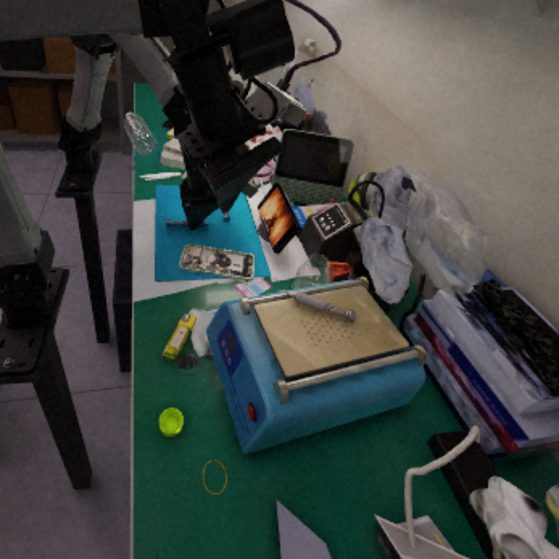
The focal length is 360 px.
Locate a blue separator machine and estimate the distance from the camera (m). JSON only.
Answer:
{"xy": [302, 389], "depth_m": 0.488}

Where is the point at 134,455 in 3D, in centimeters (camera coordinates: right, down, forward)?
(-18.9, 20.7, 46.8)

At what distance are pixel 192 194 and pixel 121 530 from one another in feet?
3.023

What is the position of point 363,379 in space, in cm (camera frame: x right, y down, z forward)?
(9.3, 11.5, 52.1)

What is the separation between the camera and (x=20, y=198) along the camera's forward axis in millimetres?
390

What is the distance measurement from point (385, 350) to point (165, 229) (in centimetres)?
48.2

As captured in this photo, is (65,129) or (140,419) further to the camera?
(65,129)

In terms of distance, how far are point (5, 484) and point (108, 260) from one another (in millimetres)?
890

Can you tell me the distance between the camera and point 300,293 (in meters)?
0.550

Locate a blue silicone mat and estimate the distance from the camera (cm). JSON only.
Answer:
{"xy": [244, 242], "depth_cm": 77.7}

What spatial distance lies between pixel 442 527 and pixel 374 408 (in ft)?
0.430

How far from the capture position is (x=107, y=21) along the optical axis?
26.3 centimetres

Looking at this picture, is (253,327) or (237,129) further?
(253,327)

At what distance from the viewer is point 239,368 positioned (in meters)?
0.512

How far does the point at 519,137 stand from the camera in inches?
22.27

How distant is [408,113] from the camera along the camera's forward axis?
74.7 cm

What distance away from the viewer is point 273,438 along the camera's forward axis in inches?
19.41

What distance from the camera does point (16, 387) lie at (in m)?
1.155

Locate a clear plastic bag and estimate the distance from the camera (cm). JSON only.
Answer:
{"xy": [442, 229], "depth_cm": 57.7}

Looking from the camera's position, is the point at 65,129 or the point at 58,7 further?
the point at 65,129
